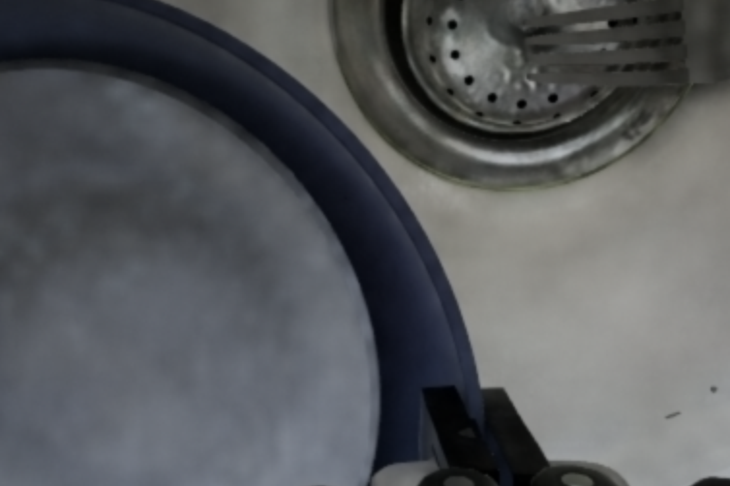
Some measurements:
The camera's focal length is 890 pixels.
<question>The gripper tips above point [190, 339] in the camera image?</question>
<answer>No.</answer>
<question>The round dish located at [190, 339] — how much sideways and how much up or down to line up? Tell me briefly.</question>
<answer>2.2 inches left and 0.1 inches up should do it.</answer>
